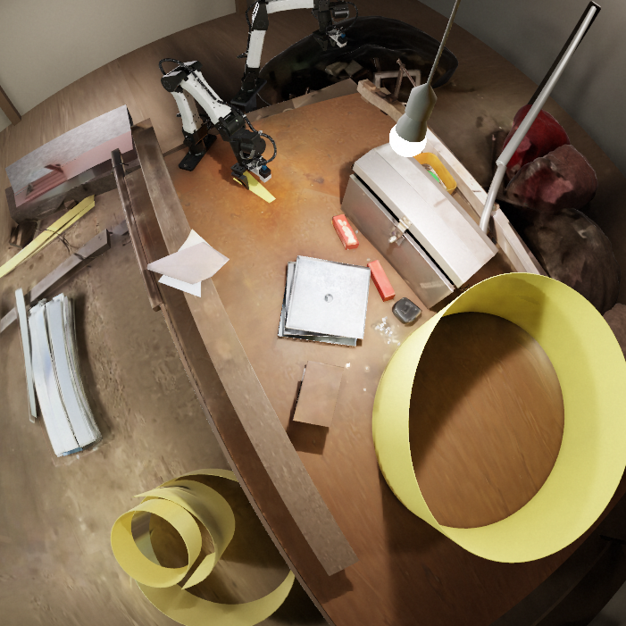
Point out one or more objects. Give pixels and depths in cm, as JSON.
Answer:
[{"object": "silver metal plate", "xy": [346, 282], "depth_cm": 107.1}, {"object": "pinkish-grey offcut", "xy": [179, 268], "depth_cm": 98.5}, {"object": "wide yellow ring", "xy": [555, 325], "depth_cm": 94.6}, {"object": "metal tool box", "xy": [372, 187], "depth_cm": 94.0}, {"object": "narrow strip", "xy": [26, 338], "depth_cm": 165.5}, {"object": "rusty girder offcut", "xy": [314, 384], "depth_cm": 90.6}]

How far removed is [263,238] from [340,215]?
26.7 centimetres

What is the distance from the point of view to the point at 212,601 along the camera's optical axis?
131.3 centimetres

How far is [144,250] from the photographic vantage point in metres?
1.102

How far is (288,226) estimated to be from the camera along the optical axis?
1.155m

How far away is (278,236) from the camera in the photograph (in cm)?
114.2

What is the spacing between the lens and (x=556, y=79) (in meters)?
1.044

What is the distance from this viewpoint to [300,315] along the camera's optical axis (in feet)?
3.389

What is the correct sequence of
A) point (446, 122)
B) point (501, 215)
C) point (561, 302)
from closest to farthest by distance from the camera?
point (561, 302) → point (501, 215) → point (446, 122)

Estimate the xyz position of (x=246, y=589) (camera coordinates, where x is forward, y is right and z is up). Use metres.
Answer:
(1.347, -0.334, -1.385)

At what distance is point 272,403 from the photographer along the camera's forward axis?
981 mm

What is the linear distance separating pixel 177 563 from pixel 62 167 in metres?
2.453

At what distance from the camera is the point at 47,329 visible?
1.680m

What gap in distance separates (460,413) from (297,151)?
3.642 ft

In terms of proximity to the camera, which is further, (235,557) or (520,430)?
(235,557)

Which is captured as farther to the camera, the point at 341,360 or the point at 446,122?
the point at 446,122

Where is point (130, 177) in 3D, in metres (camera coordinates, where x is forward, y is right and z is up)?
(1.199, -0.732, 0.542)

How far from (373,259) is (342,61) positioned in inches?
69.01
